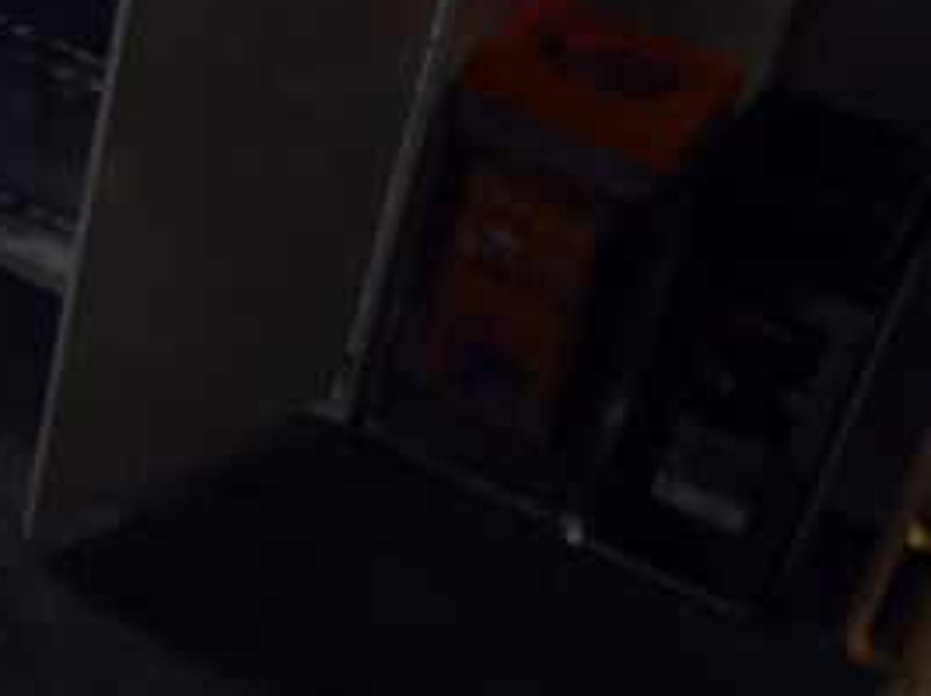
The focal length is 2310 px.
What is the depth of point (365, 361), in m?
3.553
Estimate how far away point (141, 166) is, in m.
2.918
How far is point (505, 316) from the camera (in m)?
3.343
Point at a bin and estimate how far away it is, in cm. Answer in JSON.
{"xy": [715, 354], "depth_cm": 320.4}
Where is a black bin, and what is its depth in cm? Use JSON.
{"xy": [729, 162], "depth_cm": 308.8}
